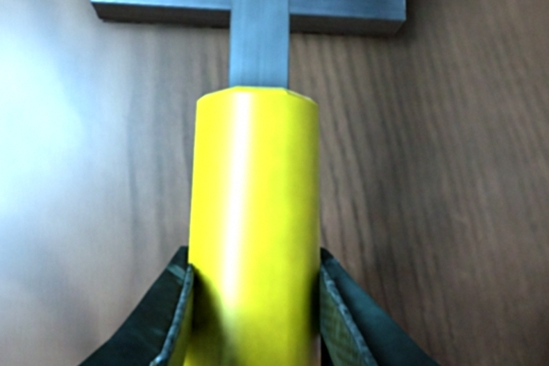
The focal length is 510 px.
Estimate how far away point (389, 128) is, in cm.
17.9
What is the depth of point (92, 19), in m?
0.19
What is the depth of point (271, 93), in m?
0.09
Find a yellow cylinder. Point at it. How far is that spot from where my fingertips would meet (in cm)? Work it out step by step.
Where the fingertips would meet: pixel (249, 273), depth ≈ 9.6 cm
Yellow cylinder: pixel (241, 342), depth ≈ 7.6 cm
Ahead = object depth − fingertip depth = 7.6 − 9.6 = -2.0 cm
Right of the fingertips ≈ -0.2 cm
Down from the fingertips ≈ 0.4 cm
Straight-line distance = √(ahead² + right² + down²) = √((-2.0)² + (-0.2)² + 0.4²) = 2.0 cm
